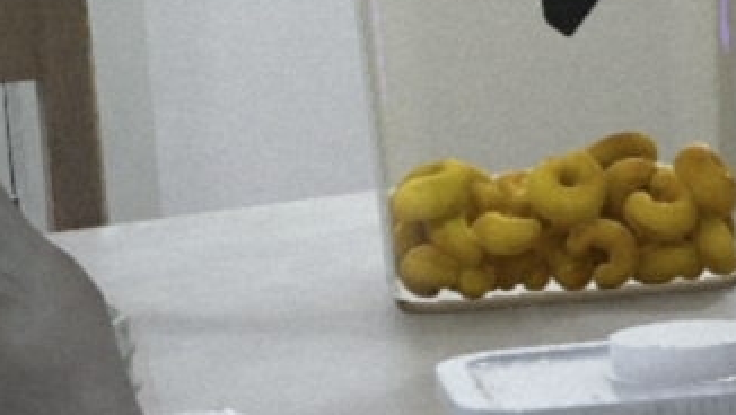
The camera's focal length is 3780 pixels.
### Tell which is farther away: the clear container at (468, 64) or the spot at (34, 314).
The clear container at (468, 64).

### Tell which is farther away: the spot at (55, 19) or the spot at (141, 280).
The spot at (55, 19).

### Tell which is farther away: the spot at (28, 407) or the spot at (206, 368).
The spot at (206, 368).

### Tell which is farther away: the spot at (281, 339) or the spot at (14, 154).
The spot at (14, 154).

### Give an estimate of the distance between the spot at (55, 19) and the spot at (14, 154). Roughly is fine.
About 4 ft.

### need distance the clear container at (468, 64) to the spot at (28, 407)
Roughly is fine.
About 3 ft.

